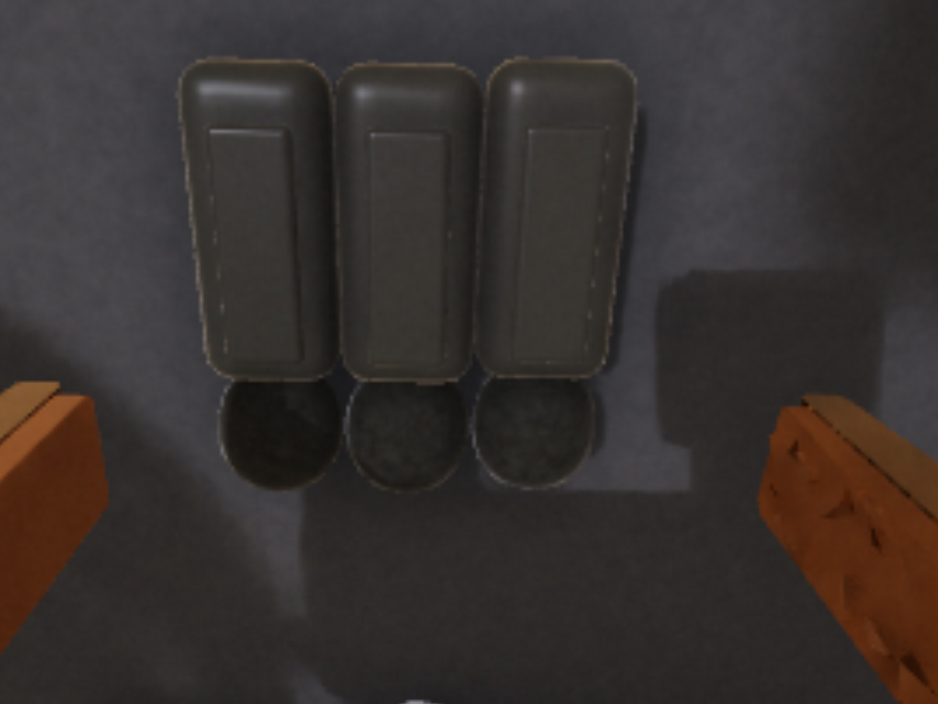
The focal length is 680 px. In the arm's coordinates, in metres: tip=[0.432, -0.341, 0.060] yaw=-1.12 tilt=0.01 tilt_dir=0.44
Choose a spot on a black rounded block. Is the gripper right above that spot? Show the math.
Black rounded block: at (281, 295)
Spot straight below the gripper: (431, 360)
Gap right in the image ≈ -0.019 m
Gap up in the image ≈ 0.008 m
Image right, in the arm's axes = (cos(yaw), sin(yaw)) = (cos(-1.12), sin(-1.12)) = (0.436, -0.900)
Image up, in the arm's axes = (-sin(yaw), cos(yaw)) = (0.900, 0.436)
Move = gap right × image right + gap up × image up = -0.019 × (0.436, -0.900) + 0.008 × (0.900, 0.436) = (-0.001, 0.021) m
Target = tip + move = (0.432, -0.341) + (-0.001, 0.021) = (0.431, -0.320) m
Distance to move = √((-0.001)² + 0.021²) = 0.021 m
Lined up (within 0.02 m)? 0.021 ≥ 0.02, so no
